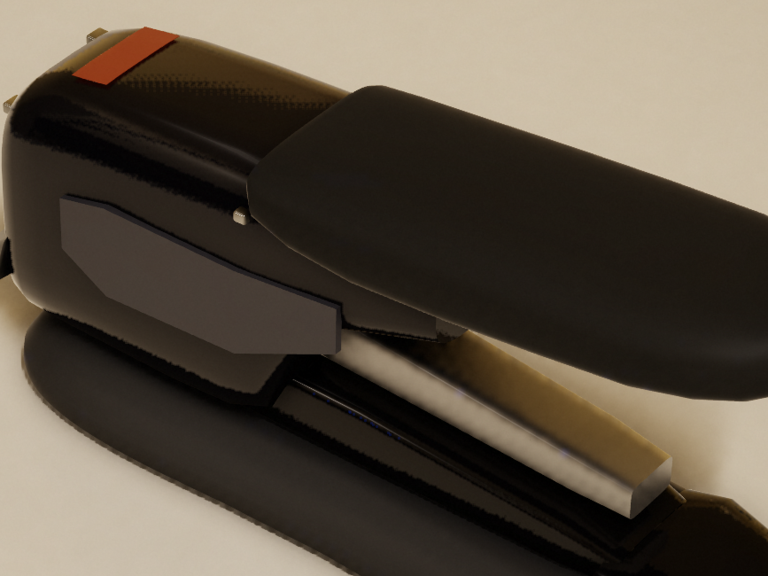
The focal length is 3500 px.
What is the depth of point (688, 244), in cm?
41.7
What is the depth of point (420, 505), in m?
0.455
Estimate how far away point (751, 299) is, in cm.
40.8
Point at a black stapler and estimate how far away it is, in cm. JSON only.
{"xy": [261, 255], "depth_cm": 44.5}
